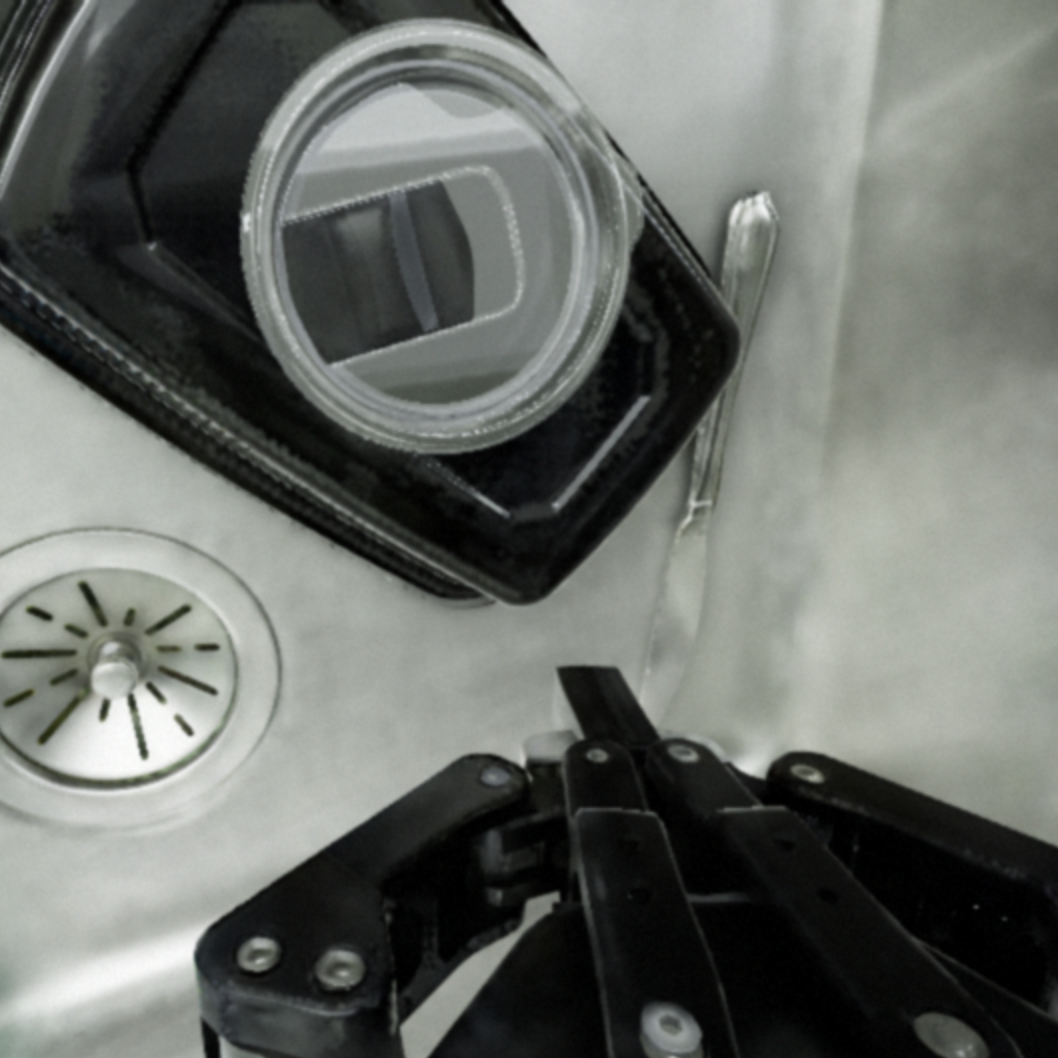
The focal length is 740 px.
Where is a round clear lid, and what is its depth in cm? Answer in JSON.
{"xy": [421, 207], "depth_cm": 16.9}
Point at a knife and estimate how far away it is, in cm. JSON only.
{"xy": [669, 651], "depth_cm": 31.7}
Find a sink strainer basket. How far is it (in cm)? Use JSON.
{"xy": [95, 683], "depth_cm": 25.7}
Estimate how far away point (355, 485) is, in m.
0.197
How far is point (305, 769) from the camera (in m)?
0.289
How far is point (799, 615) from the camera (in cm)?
32.0
